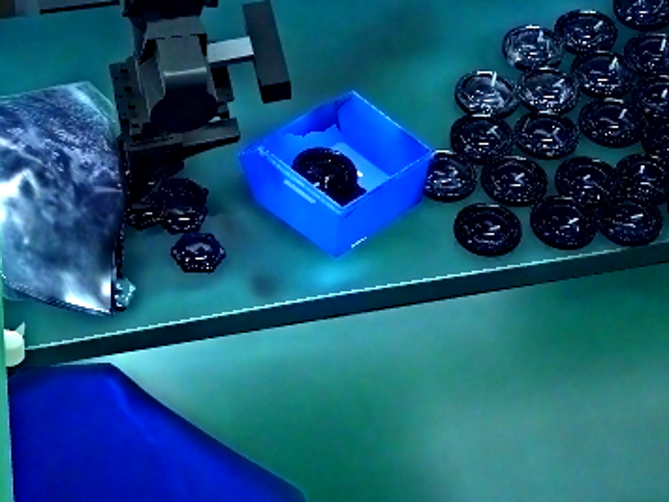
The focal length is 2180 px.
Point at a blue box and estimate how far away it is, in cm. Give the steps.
Location: (393, 151)
Endpoints: (274, 214), (403, 128)
Span in pixels = sqrt((403 - 274)^2 + (214 - 128)^2) = 155 px
Physical span ≈ 14.1 cm
Distance = focal length * physical span / span in pixels = 2180 * 14.1 / 155 = 198.3 cm
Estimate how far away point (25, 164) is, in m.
1.892
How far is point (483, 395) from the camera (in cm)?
189.8
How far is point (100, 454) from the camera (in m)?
1.803
